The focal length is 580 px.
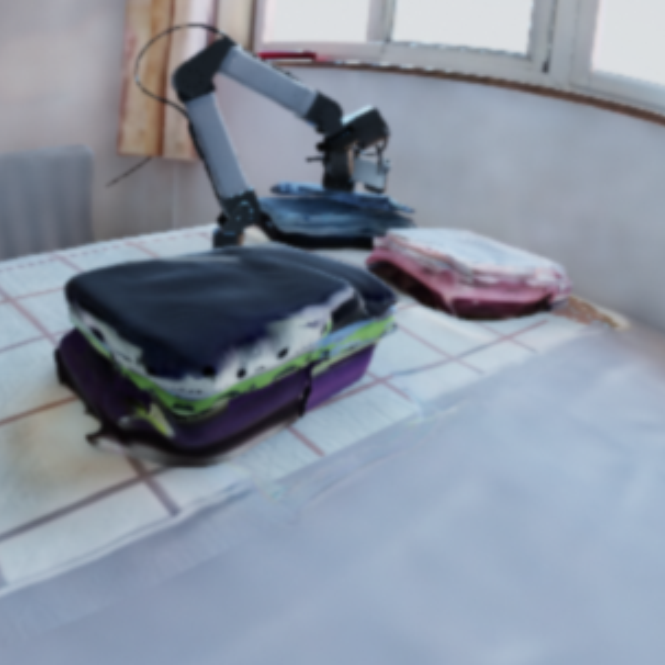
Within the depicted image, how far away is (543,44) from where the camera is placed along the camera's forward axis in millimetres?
1373

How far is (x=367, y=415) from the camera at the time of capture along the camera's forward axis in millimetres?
663

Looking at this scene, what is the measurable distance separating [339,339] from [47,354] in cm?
38.4

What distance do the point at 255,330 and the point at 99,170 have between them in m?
1.941

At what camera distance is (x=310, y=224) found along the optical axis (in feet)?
4.165

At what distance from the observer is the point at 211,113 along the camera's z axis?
3.147 feet

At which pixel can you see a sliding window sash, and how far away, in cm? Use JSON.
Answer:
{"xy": [545, 7], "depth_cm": 133.4}

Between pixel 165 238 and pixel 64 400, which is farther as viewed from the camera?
pixel 165 238

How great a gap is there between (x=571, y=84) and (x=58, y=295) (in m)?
1.307

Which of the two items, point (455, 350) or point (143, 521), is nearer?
point (143, 521)

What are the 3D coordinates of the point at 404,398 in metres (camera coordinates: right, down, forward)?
(0.090, 0.080, 0.712)

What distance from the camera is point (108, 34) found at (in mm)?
1938

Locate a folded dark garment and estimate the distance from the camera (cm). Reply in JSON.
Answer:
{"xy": [244, 301], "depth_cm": 56.8}

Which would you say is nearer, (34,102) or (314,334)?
(314,334)

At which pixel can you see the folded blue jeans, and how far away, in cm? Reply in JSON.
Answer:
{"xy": [356, 196], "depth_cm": 128.3}

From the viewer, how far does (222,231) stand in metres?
1.040

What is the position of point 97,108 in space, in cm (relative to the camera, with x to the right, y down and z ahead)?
(-88.4, -90.7, 203.0)

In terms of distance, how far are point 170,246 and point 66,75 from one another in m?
1.261

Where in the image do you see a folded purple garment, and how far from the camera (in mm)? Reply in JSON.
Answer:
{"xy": [194, 429], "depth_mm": 491}

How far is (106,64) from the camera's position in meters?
1.984

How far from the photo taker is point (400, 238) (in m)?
1.128
